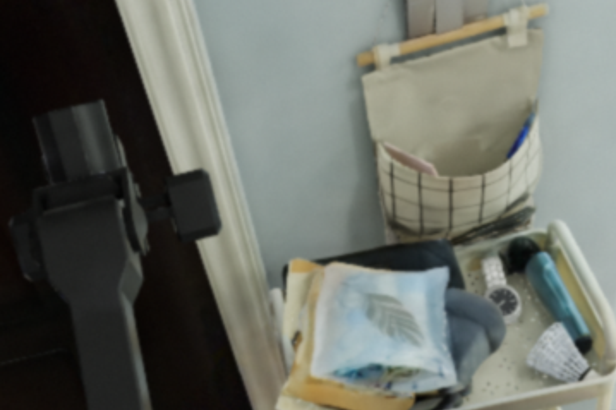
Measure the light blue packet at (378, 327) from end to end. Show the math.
True size ≈ 14.5 cm
Edge pixels: (312, 325), (447, 330)
Apparent size = √((447 − 312)² + (330 − 325)²) = 135 px
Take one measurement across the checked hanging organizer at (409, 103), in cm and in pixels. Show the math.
True size ≈ 19.3 cm
Edge pixels: (367, 116), (537, 88)
Apparent size = √((537 − 367)² + (116 − 88)²) = 172 px
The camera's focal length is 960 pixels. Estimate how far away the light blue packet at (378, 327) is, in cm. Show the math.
Depth = focal length × true size ÷ apparent size = 960 × 14.5 ÷ 135 = 103.1 cm
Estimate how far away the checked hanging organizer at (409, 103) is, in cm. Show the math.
Depth = focal length × true size ÷ apparent size = 960 × 19.3 ÷ 172 = 107.7 cm
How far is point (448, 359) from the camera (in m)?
1.006
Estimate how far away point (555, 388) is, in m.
1.025
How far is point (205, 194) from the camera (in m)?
0.860
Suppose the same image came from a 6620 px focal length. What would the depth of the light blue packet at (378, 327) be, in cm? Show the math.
Depth = focal length × true size ÷ apparent size = 6620 × 14.5 ÷ 135 = 711.0 cm
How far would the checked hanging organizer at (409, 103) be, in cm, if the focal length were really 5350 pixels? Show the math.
Depth = focal length × true size ÷ apparent size = 5350 × 19.3 ÷ 172 = 600.3 cm
